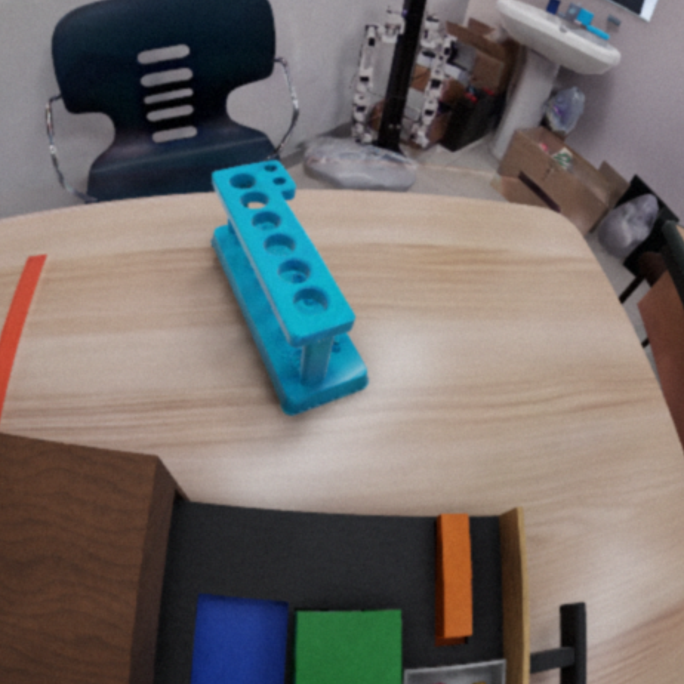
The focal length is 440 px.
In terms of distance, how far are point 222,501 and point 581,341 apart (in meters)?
0.305

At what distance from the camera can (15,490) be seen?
140 millimetres

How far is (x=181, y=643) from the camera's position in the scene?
0.546 ft

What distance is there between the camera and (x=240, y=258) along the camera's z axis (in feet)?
1.018

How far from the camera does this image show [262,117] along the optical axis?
135.9 cm

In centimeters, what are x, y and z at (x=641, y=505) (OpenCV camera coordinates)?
(22.8, 11.5, 26.1)

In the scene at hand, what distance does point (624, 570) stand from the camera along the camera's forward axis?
0.233m

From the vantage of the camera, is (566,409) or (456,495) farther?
(566,409)

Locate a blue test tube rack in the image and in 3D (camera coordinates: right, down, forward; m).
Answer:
(287, 290), at (-0.028, -0.026, 0.225)

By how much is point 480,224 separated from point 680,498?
11.90 inches

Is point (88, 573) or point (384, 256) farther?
point (384, 256)

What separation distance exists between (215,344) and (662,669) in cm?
40.0

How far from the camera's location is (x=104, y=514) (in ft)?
0.471

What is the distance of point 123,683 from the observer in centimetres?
10.9

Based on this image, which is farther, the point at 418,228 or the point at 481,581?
the point at 418,228

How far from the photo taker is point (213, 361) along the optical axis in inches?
10.90

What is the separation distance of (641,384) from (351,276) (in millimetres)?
269

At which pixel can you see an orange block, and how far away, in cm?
(455,533), 21.0 cm

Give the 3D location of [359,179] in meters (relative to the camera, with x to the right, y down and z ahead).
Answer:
(0.070, -0.604, 1.571)
